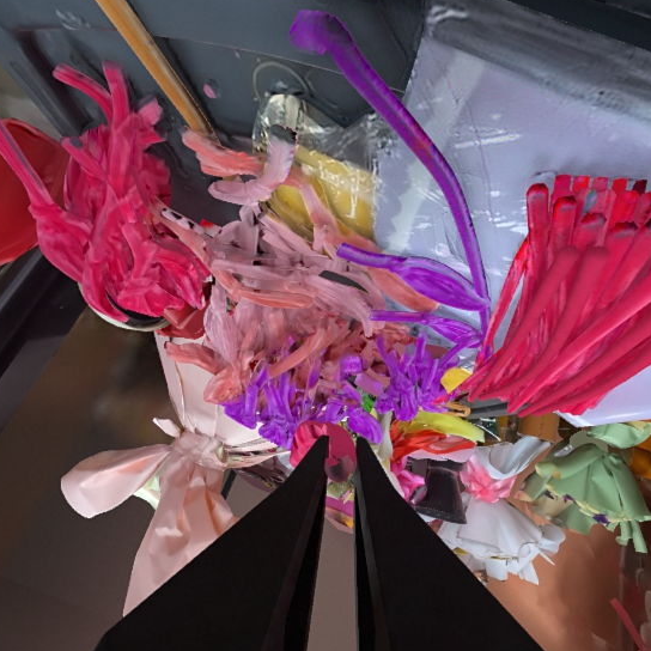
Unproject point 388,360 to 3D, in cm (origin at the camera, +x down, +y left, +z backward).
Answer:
(3.5, -6.2, -30.8)

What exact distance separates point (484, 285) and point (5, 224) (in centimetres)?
31.2

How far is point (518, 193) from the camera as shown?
5.38 inches

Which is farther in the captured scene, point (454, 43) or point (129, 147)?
point (129, 147)

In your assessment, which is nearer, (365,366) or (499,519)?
(365,366)

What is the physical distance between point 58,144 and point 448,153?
0.271 meters

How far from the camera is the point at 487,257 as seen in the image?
180mm

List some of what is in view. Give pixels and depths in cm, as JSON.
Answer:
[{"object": "small green wrapped bouquet", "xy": [580, 478], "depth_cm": 83.4}, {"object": "pale pink flower", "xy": [318, 213], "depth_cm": 20.3}, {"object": "loose purple petal", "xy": [429, 278], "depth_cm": 22.0}, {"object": "white wrapped bouquet", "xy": [499, 534], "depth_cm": 83.7}]

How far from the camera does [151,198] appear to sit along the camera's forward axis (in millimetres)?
232

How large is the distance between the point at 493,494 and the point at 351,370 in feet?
2.856

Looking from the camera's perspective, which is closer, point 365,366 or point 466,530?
point 365,366

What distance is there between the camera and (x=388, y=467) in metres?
0.586

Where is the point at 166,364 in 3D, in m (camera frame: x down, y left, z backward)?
(0.059, 0.234, -0.498)

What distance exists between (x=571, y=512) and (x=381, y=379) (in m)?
1.070

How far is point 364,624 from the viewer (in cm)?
7.4

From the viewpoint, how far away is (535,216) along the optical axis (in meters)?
0.120

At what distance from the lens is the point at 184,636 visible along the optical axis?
3.8cm

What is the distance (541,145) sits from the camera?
11.5cm
